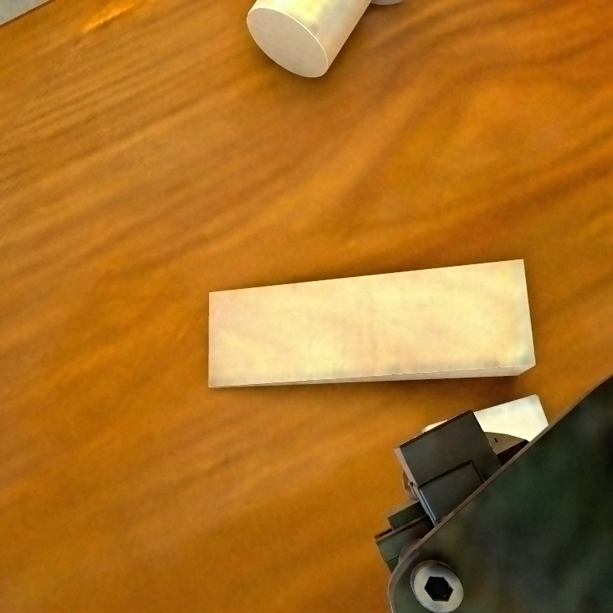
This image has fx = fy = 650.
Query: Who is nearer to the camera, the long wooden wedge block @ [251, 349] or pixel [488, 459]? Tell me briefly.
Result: I'd say pixel [488, 459].
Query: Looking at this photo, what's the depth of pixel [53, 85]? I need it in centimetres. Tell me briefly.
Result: 22.4cm or so.
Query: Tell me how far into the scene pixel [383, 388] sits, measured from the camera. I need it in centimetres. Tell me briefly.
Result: 19.1cm, roughly.
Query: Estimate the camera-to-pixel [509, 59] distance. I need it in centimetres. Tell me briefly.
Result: Close to 21.4cm.
